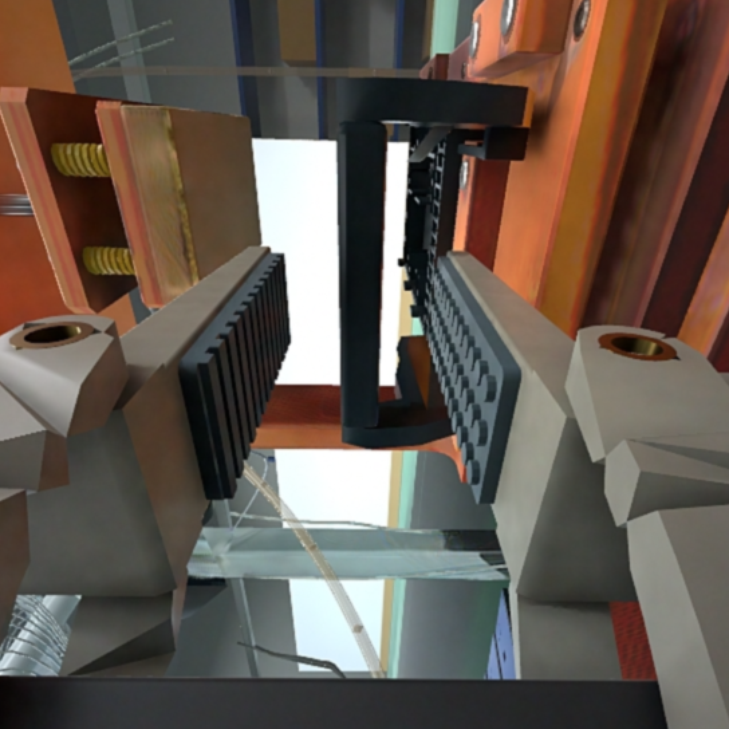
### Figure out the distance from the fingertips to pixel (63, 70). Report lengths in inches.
10.0 in

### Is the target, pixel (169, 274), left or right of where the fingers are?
Left

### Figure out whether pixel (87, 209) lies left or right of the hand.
Left

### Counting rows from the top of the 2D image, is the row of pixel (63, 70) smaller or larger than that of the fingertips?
Smaller

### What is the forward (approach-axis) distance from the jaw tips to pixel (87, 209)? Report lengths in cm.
10.1 cm

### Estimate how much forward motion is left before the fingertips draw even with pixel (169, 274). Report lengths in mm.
82 mm

